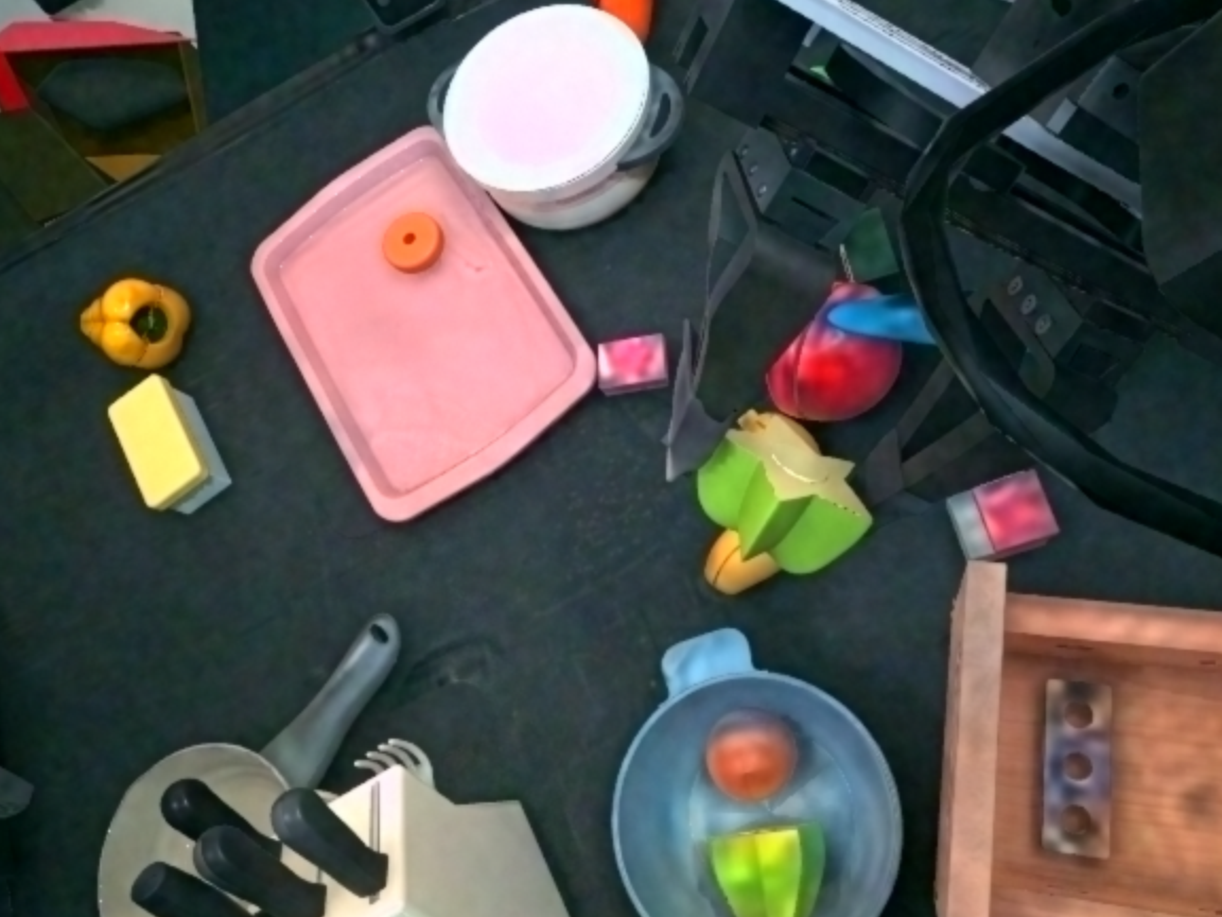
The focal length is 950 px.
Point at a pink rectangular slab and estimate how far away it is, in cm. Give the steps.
Pixel: (497, 368)
Edges: (312, 392), (526, 252)
Span in the image = sqrt((526 - 312)**2 + (392 - 252)**2) = 256 px
True span ~ 14.9 cm
Distance from the camera = focal length * true span / span in the image = 950 * 14.9 / 256 = 55.3 cm
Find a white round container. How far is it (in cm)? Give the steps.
Pixel: (525, 130)
Edges: (449, 146), (640, 50)
Span in the image = sqrt((640 - 449)**2 + (146 - 50)**2) = 214 px
True span ~ 11.5 cm
Distance from the camera = focal length * true span / span in the image = 950 * 11.5 / 214 = 51.1 cm
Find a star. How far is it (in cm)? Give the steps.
Pixel: (824, 512)
Edges: (738, 430), (832, 560)
Span in the image = sqrt((832 - 738)**2 + (560 - 430)**2) = 160 px
True span ~ 4.4 cm
Distance from the camera = focal length * true span / span in the image = 950 * 4.4 / 160 = 26.1 cm
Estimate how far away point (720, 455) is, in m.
0.257
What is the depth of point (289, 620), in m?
0.527
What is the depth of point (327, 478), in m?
0.546
